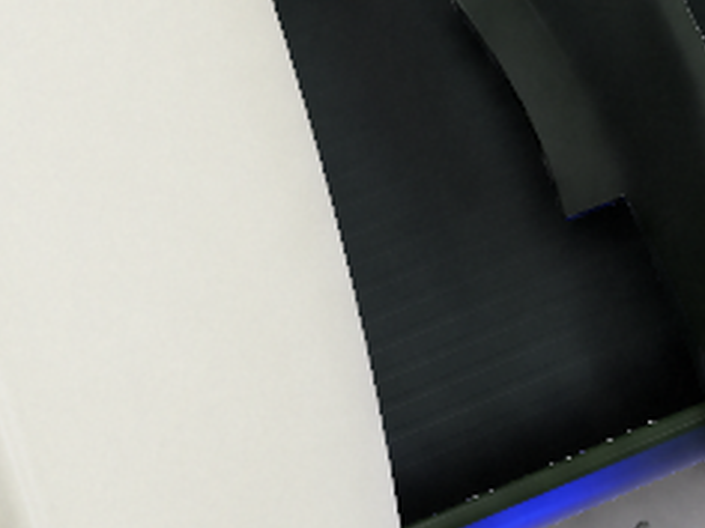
What depth does the camera see pixel (189, 341) at? Reply in plain English.
=> I'd say 6.5 centimeters.
Find out if pixel (470, 120) is farther than 58 centimeters from the camera
=> no
What depth does the camera see pixel (604, 252) at? Reply in plain English.
=> Around 23.7 centimeters.
Is pixel (156, 511) located more distant from the camera compared to pixel (676, 478)?
=> no
Pixel (189, 341) and pixel (551, 457): distance? Reply in plain English.
=> They're about 17.3 centimeters apart.
